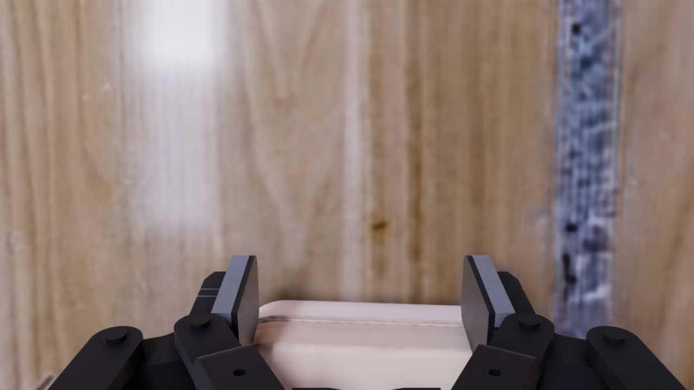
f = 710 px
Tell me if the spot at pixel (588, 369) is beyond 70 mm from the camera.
Yes.
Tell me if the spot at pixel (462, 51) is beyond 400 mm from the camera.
No.
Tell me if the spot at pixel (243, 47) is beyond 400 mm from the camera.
No.
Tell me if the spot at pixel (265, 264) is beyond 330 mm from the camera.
No.
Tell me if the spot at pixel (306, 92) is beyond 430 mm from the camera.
No.
